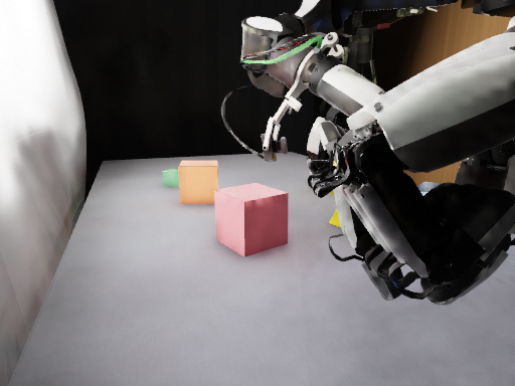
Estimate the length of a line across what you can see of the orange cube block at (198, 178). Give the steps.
Actual size ≈ 7.0 cm
Endpoints: (198, 160), (198, 204)
Size in pixels = 204 − 160 = 44 px
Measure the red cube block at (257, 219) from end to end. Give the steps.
Actual size ≈ 8.0 cm
Endpoints: (216, 221), (287, 218)
Size in pixels = √((287 − 216)² + (221 − 218)²) = 71 px
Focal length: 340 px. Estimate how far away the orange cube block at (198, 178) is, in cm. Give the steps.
Distance = focal length × actual size ÷ size in pixels = 340 × 7.0 ÷ 44 = 54.1 cm
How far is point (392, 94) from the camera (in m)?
0.147
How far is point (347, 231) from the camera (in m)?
0.221
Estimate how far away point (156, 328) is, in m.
0.239
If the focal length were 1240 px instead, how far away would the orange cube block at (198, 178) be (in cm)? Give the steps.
Distance = focal length × actual size ÷ size in pixels = 1240 × 7.0 ÷ 44 = 197.3 cm
